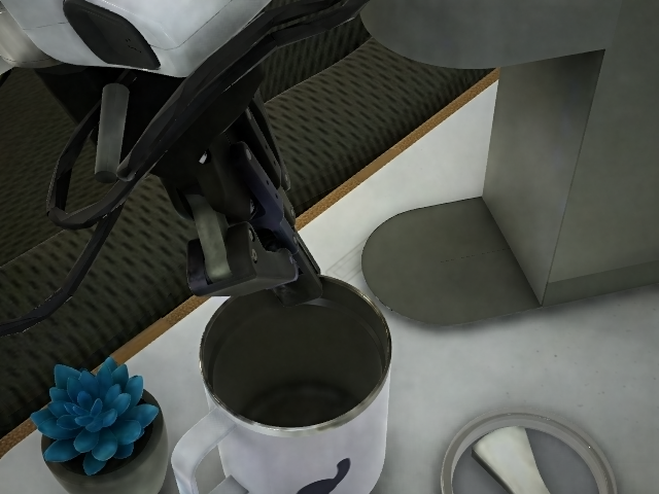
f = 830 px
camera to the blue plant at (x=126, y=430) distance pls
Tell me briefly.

0.402 m from the camera.

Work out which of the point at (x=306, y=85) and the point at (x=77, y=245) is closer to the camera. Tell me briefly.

The point at (x=77, y=245), I think.

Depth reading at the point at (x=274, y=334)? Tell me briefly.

0.438 m, roughly.

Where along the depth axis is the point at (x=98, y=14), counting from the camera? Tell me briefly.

0.226 m from the camera.

